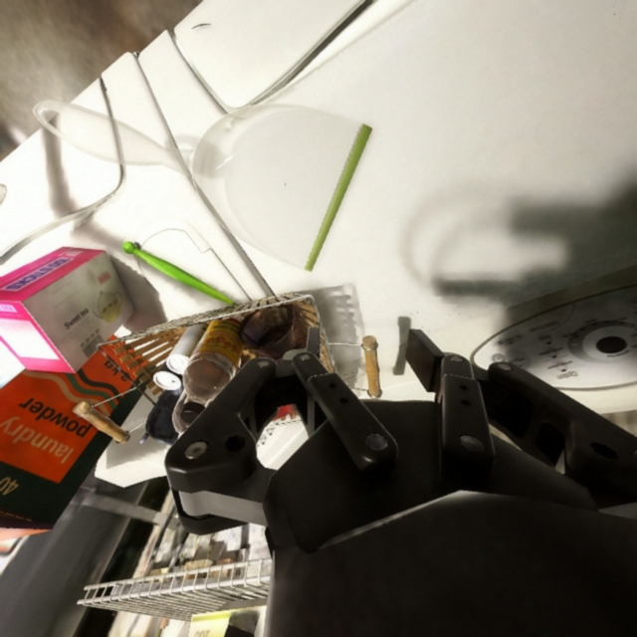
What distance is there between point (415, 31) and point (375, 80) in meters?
0.052

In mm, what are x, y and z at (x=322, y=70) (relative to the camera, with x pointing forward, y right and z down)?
(292, 5, -278)

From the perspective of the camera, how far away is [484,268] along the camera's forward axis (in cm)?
41.8

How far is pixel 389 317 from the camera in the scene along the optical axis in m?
0.476

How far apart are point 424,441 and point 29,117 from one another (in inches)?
68.87

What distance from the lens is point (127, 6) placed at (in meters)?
0.865

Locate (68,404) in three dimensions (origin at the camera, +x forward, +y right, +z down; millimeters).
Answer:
(397, -382, 131)

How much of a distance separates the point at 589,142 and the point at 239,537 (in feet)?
3.720

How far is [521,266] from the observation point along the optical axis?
0.414 meters

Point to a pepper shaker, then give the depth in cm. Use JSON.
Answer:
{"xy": [169, 381], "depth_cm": 41.5}

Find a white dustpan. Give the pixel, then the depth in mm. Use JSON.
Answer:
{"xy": [235, 160], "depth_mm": 333}

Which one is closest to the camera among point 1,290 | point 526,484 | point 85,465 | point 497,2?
point 526,484

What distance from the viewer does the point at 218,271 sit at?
415 millimetres

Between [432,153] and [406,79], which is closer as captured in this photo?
[406,79]

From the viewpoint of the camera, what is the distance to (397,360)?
1.648 feet

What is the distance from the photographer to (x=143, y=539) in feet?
3.124

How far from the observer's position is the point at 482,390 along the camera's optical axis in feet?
0.378

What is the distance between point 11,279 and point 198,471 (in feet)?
1.425

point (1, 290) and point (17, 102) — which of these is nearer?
point (1, 290)
